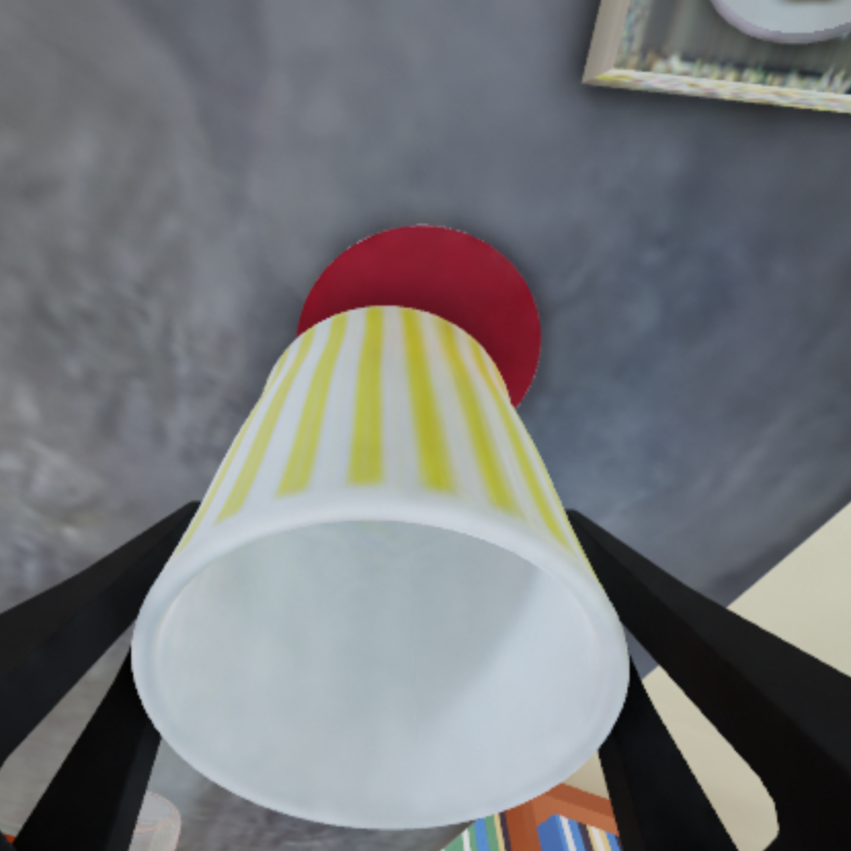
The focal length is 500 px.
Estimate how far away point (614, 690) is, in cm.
7.7
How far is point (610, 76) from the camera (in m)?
0.13
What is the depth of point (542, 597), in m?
0.11
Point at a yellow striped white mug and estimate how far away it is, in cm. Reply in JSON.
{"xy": [310, 577], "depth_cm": 14.0}
